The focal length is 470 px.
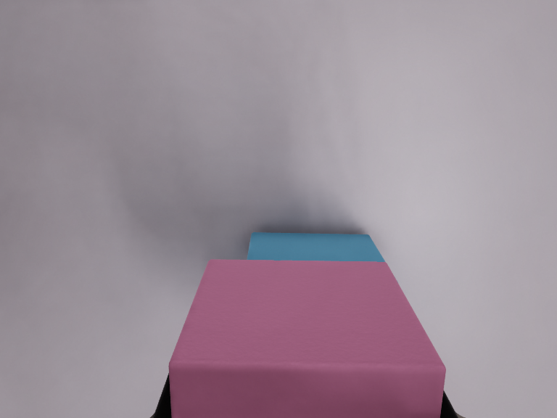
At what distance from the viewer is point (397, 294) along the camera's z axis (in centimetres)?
13.5

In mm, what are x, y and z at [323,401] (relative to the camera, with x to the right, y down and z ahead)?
(10, 42, 104)

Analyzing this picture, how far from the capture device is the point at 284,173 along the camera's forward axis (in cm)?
23.3

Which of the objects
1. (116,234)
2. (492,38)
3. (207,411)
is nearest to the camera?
(207,411)

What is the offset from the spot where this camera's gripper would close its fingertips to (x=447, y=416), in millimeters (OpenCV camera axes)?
(32, -2, -33)

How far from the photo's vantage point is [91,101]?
22.4 centimetres

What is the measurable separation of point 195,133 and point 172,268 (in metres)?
0.071

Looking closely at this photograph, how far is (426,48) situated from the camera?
0.715 ft

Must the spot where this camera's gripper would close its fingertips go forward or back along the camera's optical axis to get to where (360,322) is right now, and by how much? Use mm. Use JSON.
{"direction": "back", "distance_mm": 21}

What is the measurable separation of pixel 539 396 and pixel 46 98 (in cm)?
30.2

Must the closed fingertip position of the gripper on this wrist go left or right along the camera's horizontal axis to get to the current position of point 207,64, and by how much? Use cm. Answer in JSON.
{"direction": "left", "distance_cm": 3.9}

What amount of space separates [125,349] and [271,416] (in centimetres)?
17.5

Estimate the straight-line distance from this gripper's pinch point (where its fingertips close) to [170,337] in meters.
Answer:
0.133

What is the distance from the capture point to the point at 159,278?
246 mm

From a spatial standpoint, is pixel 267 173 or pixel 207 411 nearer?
pixel 207 411

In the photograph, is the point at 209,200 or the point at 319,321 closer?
the point at 319,321

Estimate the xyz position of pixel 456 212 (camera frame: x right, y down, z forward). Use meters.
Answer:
(0.089, 0.002, 0.238)

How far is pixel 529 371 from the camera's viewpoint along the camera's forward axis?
26.1cm

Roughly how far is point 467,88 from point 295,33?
84 mm

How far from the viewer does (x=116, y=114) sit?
0.225 metres

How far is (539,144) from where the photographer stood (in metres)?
0.229

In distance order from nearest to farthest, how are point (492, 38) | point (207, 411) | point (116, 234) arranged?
1. point (207, 411)
2. point (492, 38)
3. point (116, 234)

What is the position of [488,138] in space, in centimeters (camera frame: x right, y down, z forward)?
(10.1, -3.4, 22.8)

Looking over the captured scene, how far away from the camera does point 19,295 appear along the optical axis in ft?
0.816

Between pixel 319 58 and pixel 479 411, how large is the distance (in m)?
0.212

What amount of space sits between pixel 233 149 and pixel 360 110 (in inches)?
2.51
